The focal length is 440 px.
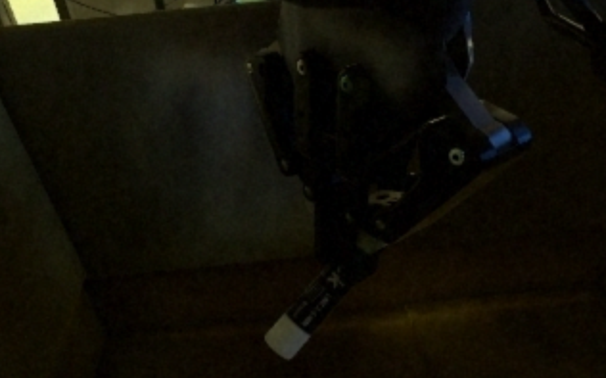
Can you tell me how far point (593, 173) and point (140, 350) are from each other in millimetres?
381

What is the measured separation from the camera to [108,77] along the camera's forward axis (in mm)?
265

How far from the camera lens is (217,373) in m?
0.338

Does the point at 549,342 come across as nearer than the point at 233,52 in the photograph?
No

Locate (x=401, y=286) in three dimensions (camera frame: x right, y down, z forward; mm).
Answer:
(87, 90, 393)

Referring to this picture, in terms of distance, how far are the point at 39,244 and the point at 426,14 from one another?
255 mm

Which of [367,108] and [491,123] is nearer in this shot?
[491,123]

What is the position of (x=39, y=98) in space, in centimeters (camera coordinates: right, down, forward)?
(-15.8, -5.2, 26.4)

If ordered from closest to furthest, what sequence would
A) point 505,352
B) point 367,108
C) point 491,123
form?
point 491,123
point 367,108
point 505,352

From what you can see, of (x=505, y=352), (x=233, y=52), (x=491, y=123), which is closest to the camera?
(x=491, y=123)

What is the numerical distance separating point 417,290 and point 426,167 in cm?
27.7

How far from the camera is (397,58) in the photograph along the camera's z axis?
14.7 cm

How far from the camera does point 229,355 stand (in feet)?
1.157

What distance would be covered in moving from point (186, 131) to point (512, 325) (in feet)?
1.026

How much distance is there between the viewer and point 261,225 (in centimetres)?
32.7

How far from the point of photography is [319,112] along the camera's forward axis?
0.184m

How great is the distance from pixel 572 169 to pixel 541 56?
92 mm

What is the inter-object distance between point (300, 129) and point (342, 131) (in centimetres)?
2.7

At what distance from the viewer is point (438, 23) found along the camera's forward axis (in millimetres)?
138

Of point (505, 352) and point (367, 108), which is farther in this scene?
point (505, 352)

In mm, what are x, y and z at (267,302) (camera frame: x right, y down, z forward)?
(-33, 103, 381)

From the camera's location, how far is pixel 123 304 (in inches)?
14.17

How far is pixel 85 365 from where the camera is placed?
1.055ft
